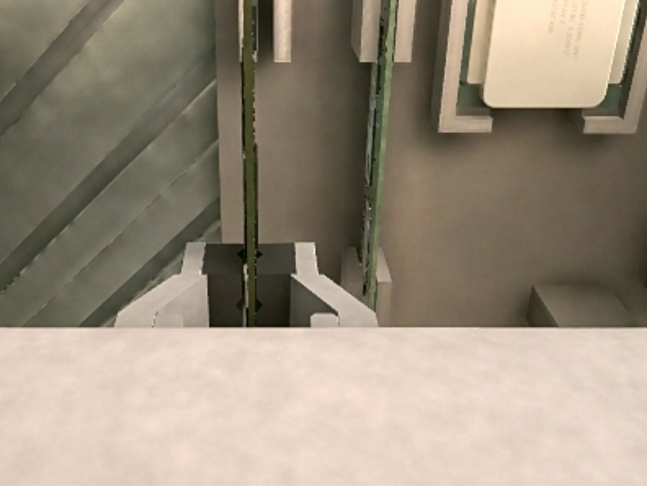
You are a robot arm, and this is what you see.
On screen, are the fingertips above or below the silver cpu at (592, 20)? Below
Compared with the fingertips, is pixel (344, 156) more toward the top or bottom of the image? Top
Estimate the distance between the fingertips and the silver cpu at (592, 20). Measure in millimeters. Approximately 128 millimetres
